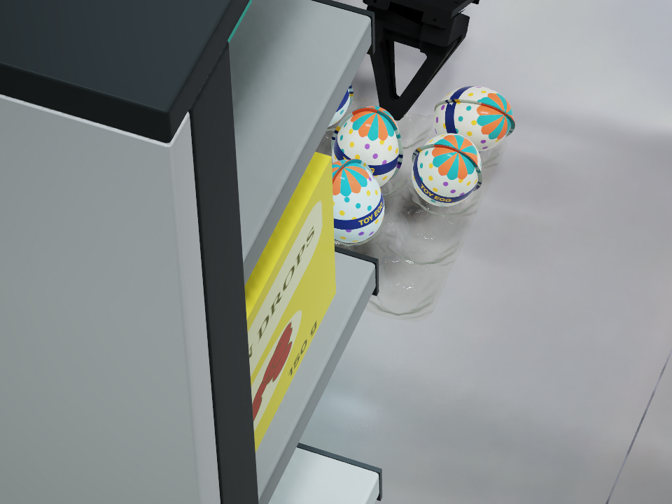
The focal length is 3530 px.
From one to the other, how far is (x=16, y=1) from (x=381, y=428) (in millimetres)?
1130

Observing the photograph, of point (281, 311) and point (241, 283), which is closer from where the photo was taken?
point (241, 283)

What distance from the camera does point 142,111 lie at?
1365mm

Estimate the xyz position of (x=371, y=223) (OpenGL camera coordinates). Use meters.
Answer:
(0.025, 0.020, -2.463)

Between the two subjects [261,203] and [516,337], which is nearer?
[261,203]

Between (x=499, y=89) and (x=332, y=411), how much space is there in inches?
12.87

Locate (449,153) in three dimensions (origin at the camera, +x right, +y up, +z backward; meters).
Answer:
(0.079, 0.069, -2.460)

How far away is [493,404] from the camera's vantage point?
250.4cm

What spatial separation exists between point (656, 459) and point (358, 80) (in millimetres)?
413

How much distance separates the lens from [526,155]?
264.7cm

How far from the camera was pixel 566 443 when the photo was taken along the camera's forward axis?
8.142 feet

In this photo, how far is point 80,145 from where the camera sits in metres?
1.397

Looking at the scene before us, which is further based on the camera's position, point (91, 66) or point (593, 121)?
point (593, 121)

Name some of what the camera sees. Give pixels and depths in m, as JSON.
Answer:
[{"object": "toy egg", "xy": [484, 129], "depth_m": 2.504}]

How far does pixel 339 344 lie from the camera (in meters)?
1.807

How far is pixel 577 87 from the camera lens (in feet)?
8.820

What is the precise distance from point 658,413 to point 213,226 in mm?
1079

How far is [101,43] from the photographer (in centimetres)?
138.2
